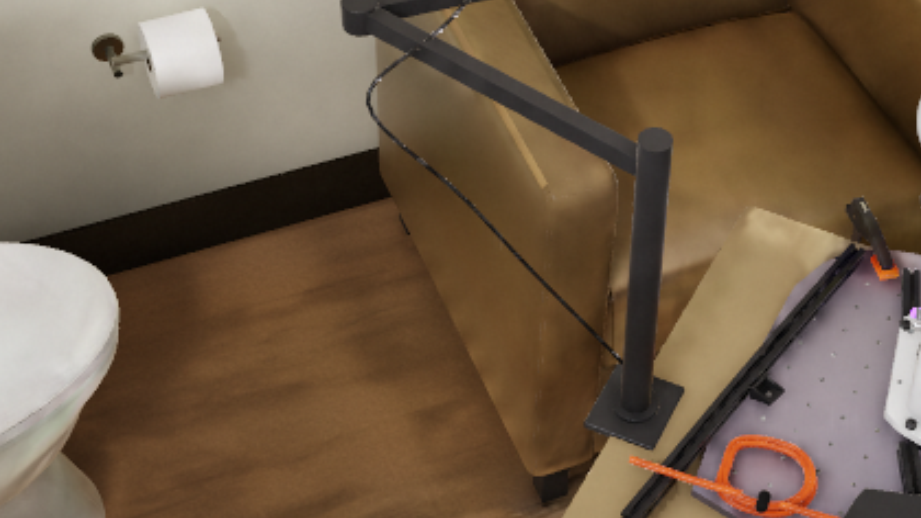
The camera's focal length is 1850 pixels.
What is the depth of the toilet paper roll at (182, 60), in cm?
281.0
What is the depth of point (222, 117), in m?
3.071
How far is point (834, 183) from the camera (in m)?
2.741
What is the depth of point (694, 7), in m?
2.989
